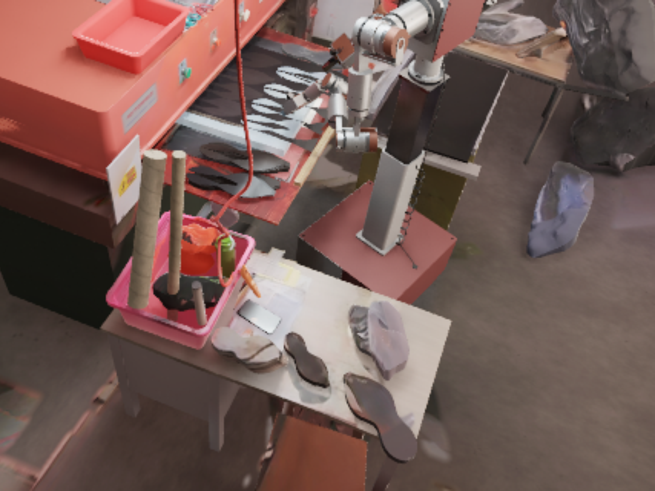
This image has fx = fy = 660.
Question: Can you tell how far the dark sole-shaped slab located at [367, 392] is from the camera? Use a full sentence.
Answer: The distance between the camera and the dark sole-shaped slab located at [367, 392] comes out to 2.26m.

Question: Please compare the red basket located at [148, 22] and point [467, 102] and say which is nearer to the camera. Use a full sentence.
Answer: Comparing the red basket located at [148, 22] with point [467, 102], the nearer to the camera is the red basket located at [148, 22].

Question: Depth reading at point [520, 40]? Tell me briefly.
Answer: Point [520, 40] sits 3.88m from the camera.

